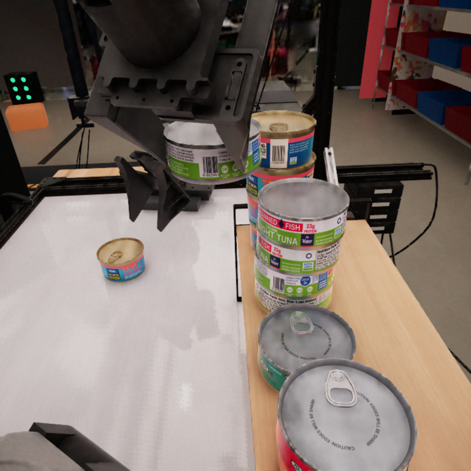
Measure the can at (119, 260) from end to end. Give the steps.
Actual size ≈ 7.8 cm
Opposite edges: (100, 265), (144, 254)
Size in the image = √((144 − 100)² + (265 − 254)²) = 45 px
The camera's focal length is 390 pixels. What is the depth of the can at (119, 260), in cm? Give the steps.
Distance from the camera = focal length × actual size ÷ size in the image = 390 × 7.8 ÷ 45 = 67.6 cm
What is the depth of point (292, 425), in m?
0.24
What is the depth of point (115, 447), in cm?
44.7
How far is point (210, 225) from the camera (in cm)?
86.2
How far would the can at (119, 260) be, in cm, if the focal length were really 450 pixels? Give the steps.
Distance from the camera = focal length × actual size ÷ size in the image = 450 × 7.8 ÷ 45 = 78.0 cm
